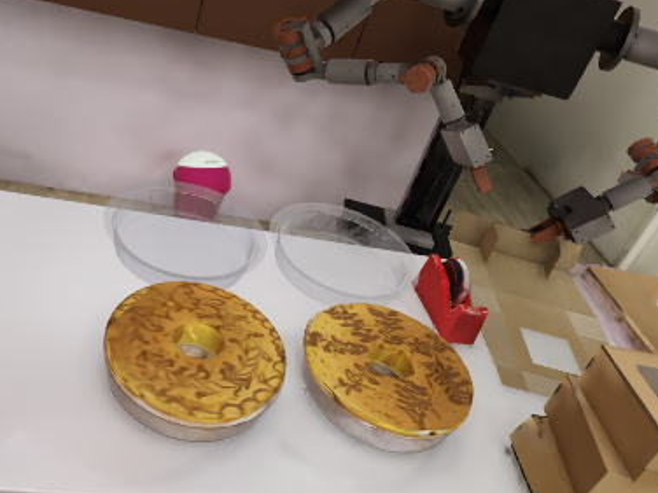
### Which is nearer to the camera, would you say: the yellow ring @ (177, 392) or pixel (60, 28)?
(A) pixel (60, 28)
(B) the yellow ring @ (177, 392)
B

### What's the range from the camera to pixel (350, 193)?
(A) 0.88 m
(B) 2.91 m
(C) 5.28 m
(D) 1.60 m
B

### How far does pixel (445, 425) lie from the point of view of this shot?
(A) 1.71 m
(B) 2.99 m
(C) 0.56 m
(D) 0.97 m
D

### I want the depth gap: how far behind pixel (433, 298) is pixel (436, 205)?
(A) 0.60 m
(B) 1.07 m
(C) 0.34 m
B

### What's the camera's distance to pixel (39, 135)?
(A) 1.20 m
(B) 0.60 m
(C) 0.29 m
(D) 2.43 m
D

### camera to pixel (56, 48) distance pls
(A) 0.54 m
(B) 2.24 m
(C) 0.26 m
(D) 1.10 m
B

